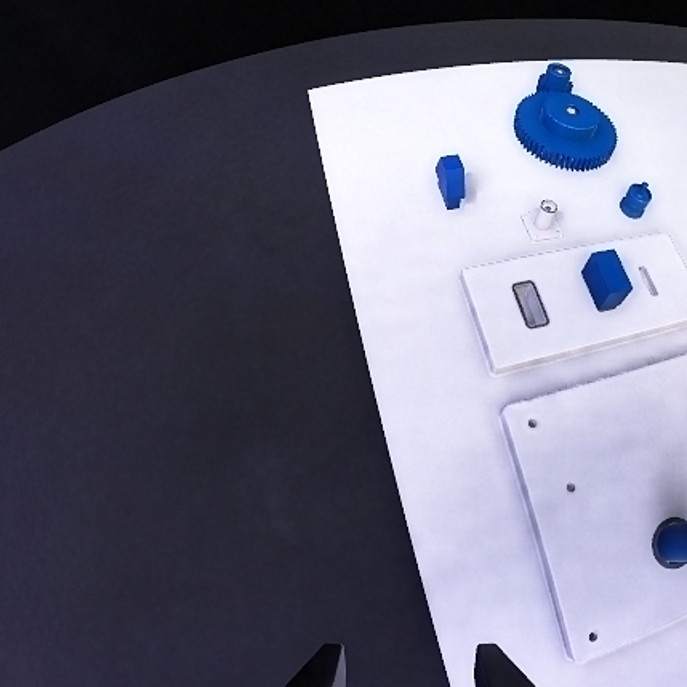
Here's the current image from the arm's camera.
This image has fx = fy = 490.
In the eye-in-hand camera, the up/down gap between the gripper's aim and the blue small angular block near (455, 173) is 13.0 centimetres up.
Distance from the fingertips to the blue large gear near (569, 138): 25.9 centimetres.
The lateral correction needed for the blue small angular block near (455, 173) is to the right.
